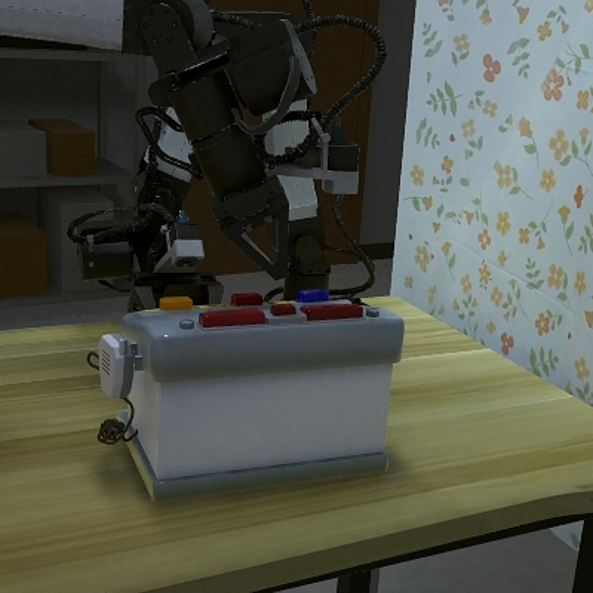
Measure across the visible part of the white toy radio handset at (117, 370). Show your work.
Physical span ≈ 5.6 cm
Endpoints: (117, 333), (117, 398)
Span in the image = 398 - 333 = 65 px
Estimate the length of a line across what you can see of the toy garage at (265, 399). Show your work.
Physical span ≈ 18.3 cm
Endpoints: (260, 295), (270, 487)
Span in the image = sqrt((270 - 260)^2 + (487 - 295)^2) = 192 px
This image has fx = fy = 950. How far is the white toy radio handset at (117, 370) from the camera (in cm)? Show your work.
Depth = focal length * physical span / span in the image = 950 * 5.6 / 65 = 81.8 cm
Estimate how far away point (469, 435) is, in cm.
99.1
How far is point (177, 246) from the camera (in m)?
1.08
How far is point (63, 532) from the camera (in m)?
0.76
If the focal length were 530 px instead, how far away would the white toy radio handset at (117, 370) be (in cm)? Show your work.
Depth = focal length * physical span / span in the image = 530 * 5.6 / 65 = 45.7 cm
